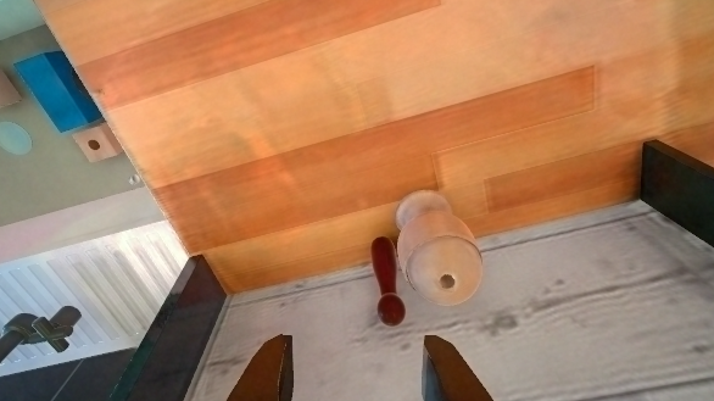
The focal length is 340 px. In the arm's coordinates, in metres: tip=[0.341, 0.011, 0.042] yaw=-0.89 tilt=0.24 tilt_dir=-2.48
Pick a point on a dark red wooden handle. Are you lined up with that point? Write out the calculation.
Dark red wooden handle: pixel (388, 310)
Where the gripper would land: (353, 207)
Error right in the picture: about 0.019 m
Error up in the picture: about -0.027 m
Picture right, in the arm's axes = (cos(yaw), sin(yaw)) = (cos(-0.89), sin(-0.89)) = (0.629, -0.777)
Picture up, in the arm's axes = (-sin(yaw), cos(yaw)) = (0.777, 0.629)
Move = error right * picture right + error up * picture up = 0.019 * (0.629, -0.777) + (-0.027) * (0.777, 0.629) = (-0.009, -0.032) m
New position = tip + move = (0.341, 0.011) + (-0.009, -0.032) = (0.332, -0.021) m
Distance to move = sqrt((-0.009)^2 + (-0.032)^2) = 0.033 m
Lined up (within 0.02 m)? 0.033 >= 0.02, so no
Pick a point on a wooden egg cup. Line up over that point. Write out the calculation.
Wooden egg cup: pixel (436, 218)
Where the gripper would land: (353, 207)
Error right in the picture: about 0.049 m
Error up in the picture: about 0.018 m, ignoring height (the point only appears below the landing spot because of the viewpoint)
Picture right, in the arm's axes = (cos(yaw), sin(yaw)) = (cos(-0.89), sin(-0.89)) = (0.629, -0.777)
Picture up, in the arm's axes = (-sin(yaw), cos(yaw)) = (0.777, 0.629)
Move = error right * picture right + error up * picture up = 0.049 * (0.629, -0.777) + 0.018 * (0.777, 0.629) = (0.045, -0.027) m
New position = tip + move = (0.341, 0.011) + (0.045, -0.027) = (0.386, -0.016) m
Distance to move = sqrt(0.045^2 + (-0.027)^2) = 0.052 m
Lined up already (within 0.02 m)? 0.052 >= 0.02, so no
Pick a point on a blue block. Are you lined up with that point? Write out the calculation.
Blue block: pixel (62, 98)
Where the gripper would land: (353, 207)
Error right in the picture: about -0.239 m
Error up in the picture: about 0.067 m
Picture right, in the arm's axes = (cos(yaw), sin(yaw)) = (cos(-0.89), sin(-0.89)) = (0.629, -0.777)
Picture up, in the arm's axes = (-sin(yaw), cos(yaw)) = (0.777, 0.629)
Move = error right * picture right + error up * picture up = -0.239 * (0.629, -0.777) + 0.067 * (0.777, 0.629) = (-0.098, 0.228) m
New position = tip + move = (0.341, 0.011) + (-0.098, 0.228) = (0.243, 0.239) m
Distance to move = sqrt((-0.098)^2 + 0.228^2) = 0.248 m
Lined up (within 0.02 m)? 0.248 >= 0.02, so no
